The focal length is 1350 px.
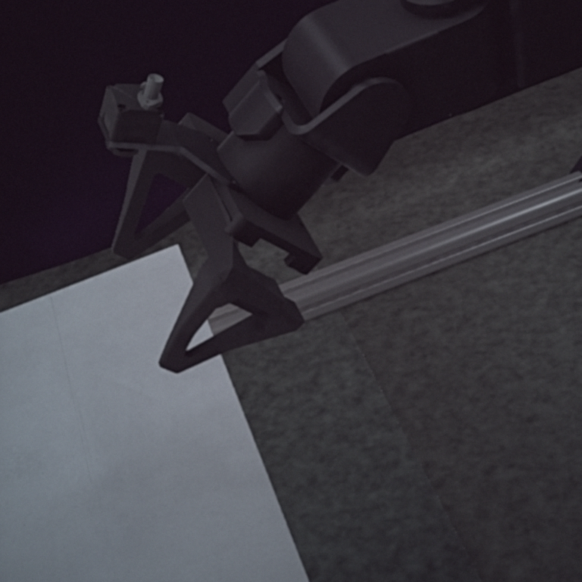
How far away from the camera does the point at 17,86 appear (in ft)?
5.813

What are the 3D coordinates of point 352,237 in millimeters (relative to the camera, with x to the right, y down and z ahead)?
(93, -80, 2023)

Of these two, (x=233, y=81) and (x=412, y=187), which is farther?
(x=412, y=187)

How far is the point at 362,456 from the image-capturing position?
1663 millimetres

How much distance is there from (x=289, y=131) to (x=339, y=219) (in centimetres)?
135.9

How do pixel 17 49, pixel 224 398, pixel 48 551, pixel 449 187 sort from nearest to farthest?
pixel 48 551, pixel 224 398, pixel 17 49, pixel 449 187

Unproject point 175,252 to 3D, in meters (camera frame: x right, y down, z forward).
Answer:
(-0.089, -0.029, 1.040)

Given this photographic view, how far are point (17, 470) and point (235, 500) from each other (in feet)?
0.541

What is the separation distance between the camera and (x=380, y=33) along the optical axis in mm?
700

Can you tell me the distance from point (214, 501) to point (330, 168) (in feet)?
0.739

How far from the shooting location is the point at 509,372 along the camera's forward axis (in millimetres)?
1710

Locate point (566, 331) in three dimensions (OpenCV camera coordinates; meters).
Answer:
(0.355, 0.052, 1.740)

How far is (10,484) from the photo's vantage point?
0.882m

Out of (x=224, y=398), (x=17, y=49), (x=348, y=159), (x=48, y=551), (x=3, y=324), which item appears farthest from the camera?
(x=17, y=49)

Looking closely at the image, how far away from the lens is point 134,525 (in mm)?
823

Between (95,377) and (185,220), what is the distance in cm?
18.0

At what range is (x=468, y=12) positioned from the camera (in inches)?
27.43

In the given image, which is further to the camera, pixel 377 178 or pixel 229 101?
pixel 377 178

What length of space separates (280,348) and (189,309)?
1.156 m

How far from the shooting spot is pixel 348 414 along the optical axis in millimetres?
1729

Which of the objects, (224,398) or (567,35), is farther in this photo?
(224,398)

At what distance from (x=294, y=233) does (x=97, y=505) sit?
0.766ft

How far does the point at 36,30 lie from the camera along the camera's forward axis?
1.744 metres
